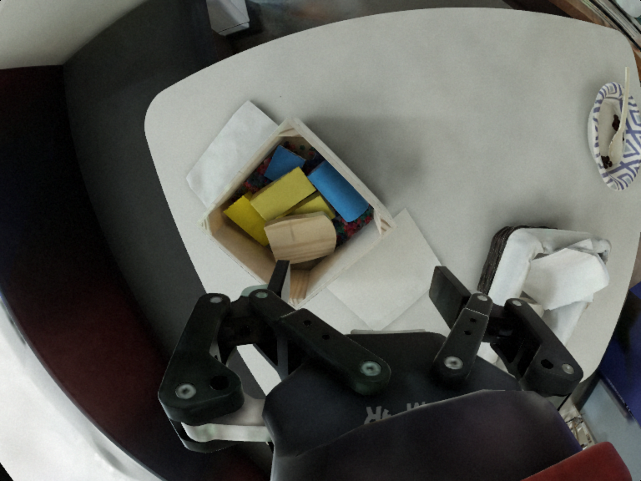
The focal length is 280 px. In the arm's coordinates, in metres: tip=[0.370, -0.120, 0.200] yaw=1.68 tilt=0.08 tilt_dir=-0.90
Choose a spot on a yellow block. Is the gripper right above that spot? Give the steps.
Yellow block: at (284, 198)
Going straight down, the gripper lands at: (352, 213)
Offset right in the picture: about -0.068 m
Offset up in the picture: about 0.018 m
Picture right, in the arm's axes = (cos(yaw), sin(yaw)) = (cos(1.68), sin(1.68)) = (-0.109, 0.994)
Picture up, in the arm's axes = (-sin(yaw), cos(yaw)) = (-0.994, -0.109)
Move = offset right * picture right + offset up * picture up = -0.068 * (-0.109, 0.994) + 0.018 * (-0.994, -0.109) = (-0.010, -0.070) m
Goal = tip + move = (0.370, -0.120) + (-0.010, -0.070) = (0.360, -0.190) m
Length of the move = sqrt((-0.010)^2 + (-0.070)^2) = 0.071 m
Lined up (within 0.02 m)? 0.071 >= 0.02, so no
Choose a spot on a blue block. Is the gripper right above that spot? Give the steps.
Blue block: at (275, 170)
Going straight down, the gripper lands at: (352, 213)
Offset right in the picture: about -0.079 m
Offset up in the picture: about 0.043 m
Picture right, in the arm's axes = (cos(yaw), sin(yaw)) = (cos(1.68), sin(1.68)) = (-0.109, 0.994)
Picture up, in the arm's axes = (-sin(yaw), cos(yaw)) = (-0.994, -0.109)
Move = offset right * picture right + offset up * picture up = -0.079 * (-0.109, 0.994) + 0.043 * (-0.994, -0.109) = (-0.034, -0.083) m
Goal = tip + move = (0.370, -0.120) + (-0.034, -0.083) = (0.336, -0.203) m
Length of the move = sqrt((-0.034)^2 + (-0.083)^2) = 0.090 m
Lined up (within 0.02 m)? 0.090 >= 0.02, so no
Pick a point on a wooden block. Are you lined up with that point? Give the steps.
Wooden block: at (297, 237)
Going straight down, the gripper lands at: (352, 213)
Offset right in the picture: about -0.055 m
Offset up in the picture: about -0.023 m
Picture right, in the arm's axes = (cos(yaw), sin(yaw)) = (cos(1.68), sin(1.68)) = (-0.109, 0.994)
Picture up, in the arm's axes = (-sin(yaw), cos(yaw)) = (-0.994, -0.109)
Move = offset right * picture right + offset up * picture up = -0.055 * (-0.109, 0.994) + (-0.023) * (-0.994, -0.109) = (0.029, -0.052) m
Goal = tip + move = (0.370, -0.120) + (0.029, -0.052) = (0.399, -0.172) m
Length of the move = sqrt(0.029^2 + (-0.052)^2) = 0.060 m
Lined up (within 0.02 m)? 0.060 >= 0.02, so no
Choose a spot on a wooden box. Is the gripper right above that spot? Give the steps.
Wooden box: at (314, 270)
Going straight down, the gripper lands at: (352, 213)
Offset right in the picture: about -0.038 m
Offset up in the picture: about -0.068 m
Picture right, in the arm's axes = (cos(yaw), sin(yaw)) = (cos(1.68), sin(1.68)) = (-0.109, 0.994)
Picture up, in the arm's axes = (-sin(yaw), cos(yaw)) = (-0.994, -0.109)
Move = offset right * picture right + offset up * picture up = -0.038 * (-0.109, 0.994) + (-0.068) * (-0.994, -0.109) = (0.072, -0.030) m
Goal = tip + move = (0.370, -0.120) + (0.072, -0.030) = (0.442, -0.150) m
Length of the move = sqrt(0.072^2 + (-0.030)^2) = 0.078 m
Lined up (within 0.02 m)? 0.078 >= 0.02, so no
